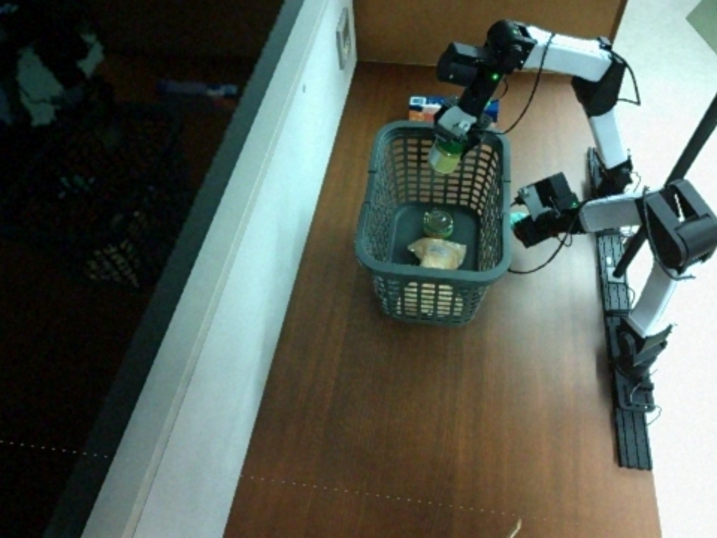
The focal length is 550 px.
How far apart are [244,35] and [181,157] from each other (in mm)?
337

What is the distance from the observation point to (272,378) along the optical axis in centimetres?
122.9

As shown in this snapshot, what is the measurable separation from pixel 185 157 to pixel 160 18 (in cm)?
20.0

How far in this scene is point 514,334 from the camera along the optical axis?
1.252m

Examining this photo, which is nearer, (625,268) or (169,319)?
(169,319)

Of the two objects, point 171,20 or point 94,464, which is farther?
point 171,20

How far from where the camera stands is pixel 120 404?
0.758 meters

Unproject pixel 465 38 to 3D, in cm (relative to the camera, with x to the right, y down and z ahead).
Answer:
(34.1, -73.5, 175.3)

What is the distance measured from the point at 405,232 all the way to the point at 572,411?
578 millimetres

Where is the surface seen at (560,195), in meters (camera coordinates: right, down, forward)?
(0.418, -0.153, 1.129)

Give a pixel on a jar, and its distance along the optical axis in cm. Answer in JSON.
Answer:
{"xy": [439, 162], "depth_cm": 119.0}

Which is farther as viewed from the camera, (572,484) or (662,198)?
(572,484)

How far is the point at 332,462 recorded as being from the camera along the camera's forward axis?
111.3 cm

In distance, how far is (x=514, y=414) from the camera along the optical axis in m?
1.143

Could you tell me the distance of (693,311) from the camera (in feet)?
6.816

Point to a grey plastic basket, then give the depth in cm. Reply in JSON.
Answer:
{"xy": [468, 286], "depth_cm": 103.1}

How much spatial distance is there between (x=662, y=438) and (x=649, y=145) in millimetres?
1457

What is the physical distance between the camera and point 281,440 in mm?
1148

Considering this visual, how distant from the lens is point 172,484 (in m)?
0.820
